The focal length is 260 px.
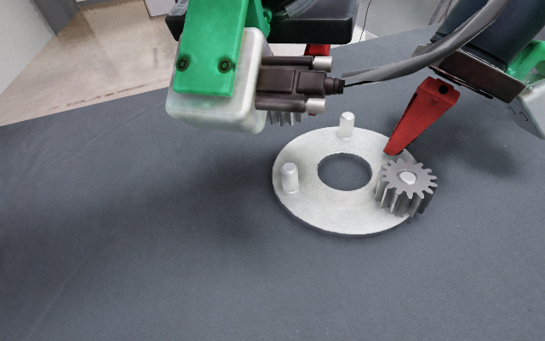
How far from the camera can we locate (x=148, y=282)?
202 millimetres

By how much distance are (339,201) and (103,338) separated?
197mm

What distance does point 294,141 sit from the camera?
11.29 inches

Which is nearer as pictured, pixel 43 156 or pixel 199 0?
pixel 199 0

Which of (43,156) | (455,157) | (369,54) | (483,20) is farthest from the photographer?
(369,54)

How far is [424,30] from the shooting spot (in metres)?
0.48

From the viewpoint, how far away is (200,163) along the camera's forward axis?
29.1 centimetres

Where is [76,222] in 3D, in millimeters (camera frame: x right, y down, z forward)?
(-186, 49, 251)

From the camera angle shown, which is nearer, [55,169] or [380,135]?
[380,135]

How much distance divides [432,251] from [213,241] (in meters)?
0.17

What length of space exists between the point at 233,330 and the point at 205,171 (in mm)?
156

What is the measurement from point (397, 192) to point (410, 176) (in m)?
0.02

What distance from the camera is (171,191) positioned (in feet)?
0.87

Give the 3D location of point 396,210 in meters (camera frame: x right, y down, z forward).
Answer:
(0.100, 0.033, 0.213)

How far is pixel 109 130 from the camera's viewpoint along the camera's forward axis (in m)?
0.36

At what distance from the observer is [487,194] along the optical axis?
225 millimetres

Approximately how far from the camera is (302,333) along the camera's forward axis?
0.17 m

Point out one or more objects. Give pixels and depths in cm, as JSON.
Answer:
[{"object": "grey planetary gear", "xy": [415, 202], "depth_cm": 19.7}, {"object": "silver carrier plate", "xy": [306, 192], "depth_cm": 23.7}]
